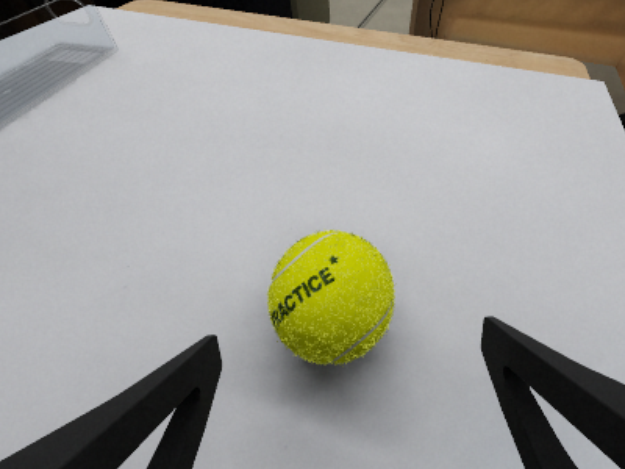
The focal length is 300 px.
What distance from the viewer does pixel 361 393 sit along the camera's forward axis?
0.570 ft

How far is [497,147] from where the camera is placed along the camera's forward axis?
0.826ft

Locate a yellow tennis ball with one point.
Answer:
(317, 307)

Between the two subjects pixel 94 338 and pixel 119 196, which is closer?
pixel 94 338

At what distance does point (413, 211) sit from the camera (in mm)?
227

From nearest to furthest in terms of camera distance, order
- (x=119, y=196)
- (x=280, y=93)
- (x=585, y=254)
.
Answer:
(x=585, y=254) < (x=119, y=196) < (x=280, y=93)

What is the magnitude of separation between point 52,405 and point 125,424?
6.19 inches

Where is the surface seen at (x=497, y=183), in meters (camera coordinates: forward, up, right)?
(0.231, 0.046, 0.160)

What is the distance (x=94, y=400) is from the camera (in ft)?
0.64

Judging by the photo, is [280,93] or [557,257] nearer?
[557,257]

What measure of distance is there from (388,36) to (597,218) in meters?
0.39

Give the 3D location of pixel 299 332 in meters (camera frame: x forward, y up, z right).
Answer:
(0.144, -0.039, -0.003)

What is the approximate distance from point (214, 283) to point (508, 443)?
185 mm

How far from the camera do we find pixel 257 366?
7.43 inches

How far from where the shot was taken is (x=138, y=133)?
1.032 feet

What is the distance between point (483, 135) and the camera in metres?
0.26

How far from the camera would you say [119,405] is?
7.8cm

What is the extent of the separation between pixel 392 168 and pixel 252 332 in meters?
0.17
